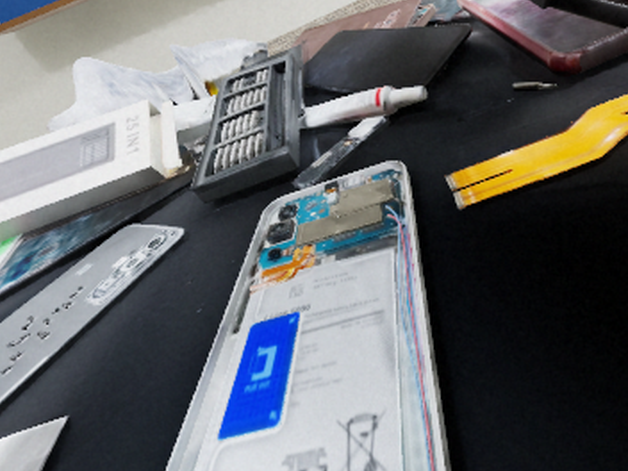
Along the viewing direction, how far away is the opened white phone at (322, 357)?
It's 0.120m away.
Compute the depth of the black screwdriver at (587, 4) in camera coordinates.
Estimated at 0.163m.
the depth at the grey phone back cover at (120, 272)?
Somewhere near 0.229m.
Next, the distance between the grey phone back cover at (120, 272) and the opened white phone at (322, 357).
0.149m or so.
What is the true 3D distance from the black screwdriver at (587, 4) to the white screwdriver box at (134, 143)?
Close to 0.314m.
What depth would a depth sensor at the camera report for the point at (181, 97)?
The point at (181, 97) sits about 0.439m away.
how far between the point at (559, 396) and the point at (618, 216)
It's about 0.064m.
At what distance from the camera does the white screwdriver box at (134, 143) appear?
I'd estimate 0.298m.
